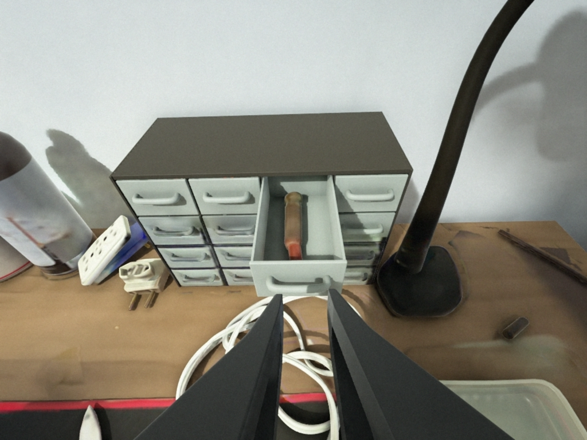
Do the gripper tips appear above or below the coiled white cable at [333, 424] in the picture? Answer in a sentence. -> In the picture, the gripper tips are above the coiled white cable at [333, 424].
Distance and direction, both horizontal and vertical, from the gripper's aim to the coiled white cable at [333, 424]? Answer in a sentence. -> You'd go 23 millimeters right and 135 millimeters down.
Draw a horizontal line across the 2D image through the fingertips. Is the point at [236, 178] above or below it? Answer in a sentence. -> The point at [236, 178] appears above the fingertips in the 2D image.
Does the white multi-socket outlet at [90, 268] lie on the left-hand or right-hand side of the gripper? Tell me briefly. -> Looks like left.
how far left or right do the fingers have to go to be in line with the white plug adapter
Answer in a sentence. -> It's 165 millimeters left.
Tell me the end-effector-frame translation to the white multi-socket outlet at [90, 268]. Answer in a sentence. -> The gripper should go 235 millimeters left, 99 millimeters down and 155 millimeters forward.
